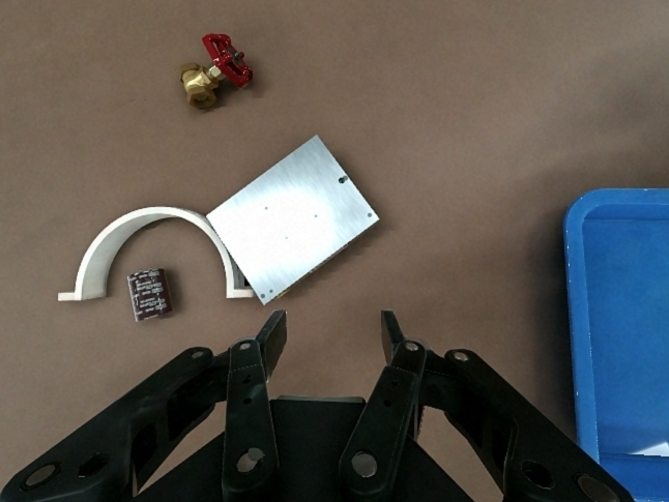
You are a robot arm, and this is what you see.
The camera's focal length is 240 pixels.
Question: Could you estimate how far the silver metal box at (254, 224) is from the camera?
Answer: It's 223 mm away.

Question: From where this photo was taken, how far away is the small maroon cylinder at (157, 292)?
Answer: That's 245 mm.

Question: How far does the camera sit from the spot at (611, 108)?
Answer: It's about 239 mm away.

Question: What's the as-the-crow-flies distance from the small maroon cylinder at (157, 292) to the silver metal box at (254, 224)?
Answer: My estimate is 121 mm.

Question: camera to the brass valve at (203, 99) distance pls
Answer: Roughly 262 mm from the viewpoint.

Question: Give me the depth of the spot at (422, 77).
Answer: Its depth is about 253 mm.

